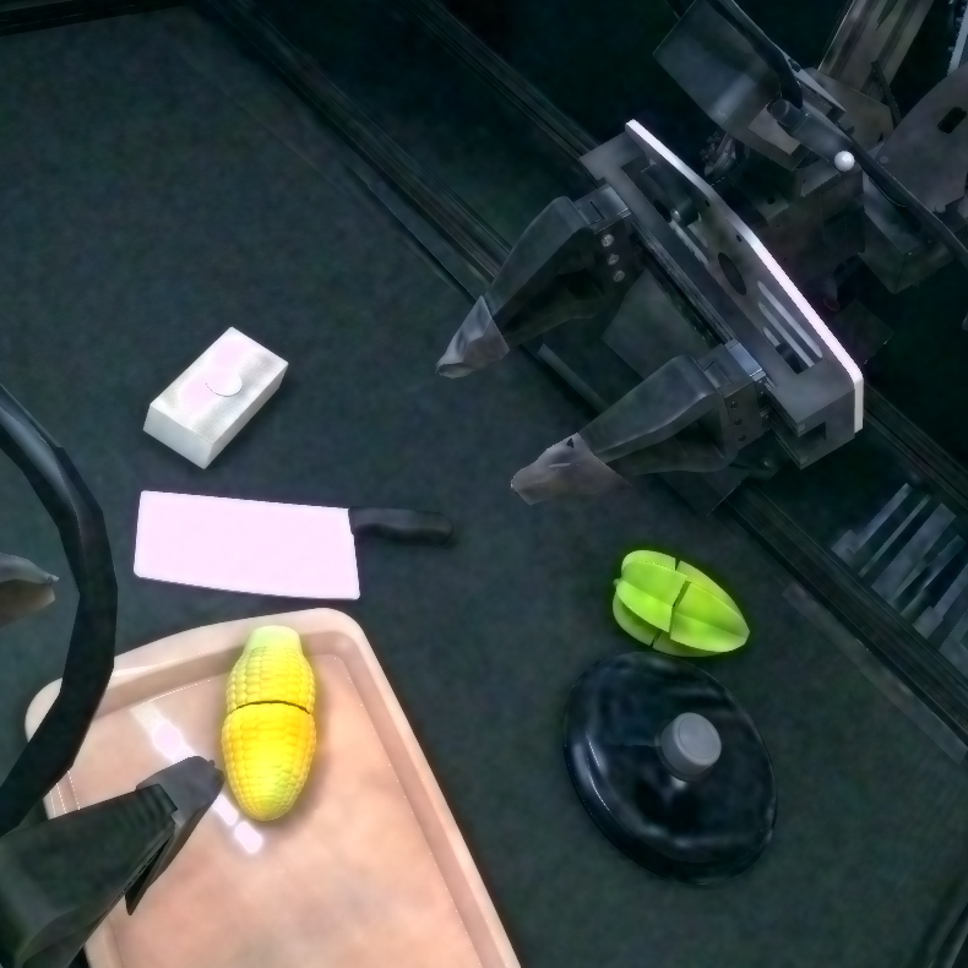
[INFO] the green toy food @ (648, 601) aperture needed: 3.2 centimeters
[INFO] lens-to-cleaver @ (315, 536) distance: 55.0 centimeters
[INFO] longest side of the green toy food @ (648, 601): 4.6 centimeters
